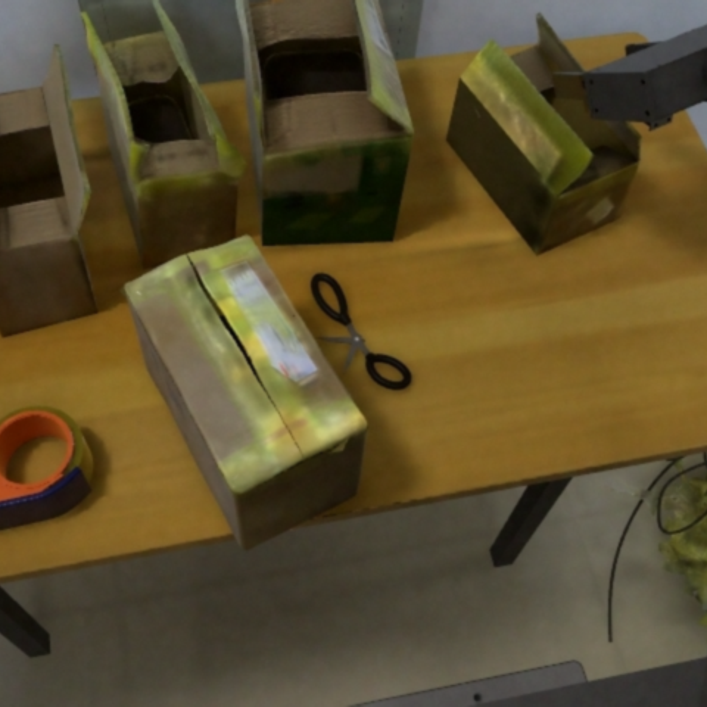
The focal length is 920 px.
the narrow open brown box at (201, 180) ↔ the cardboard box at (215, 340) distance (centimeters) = 22.2
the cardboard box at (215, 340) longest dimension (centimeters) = 27.6
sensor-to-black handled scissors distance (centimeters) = 102.0
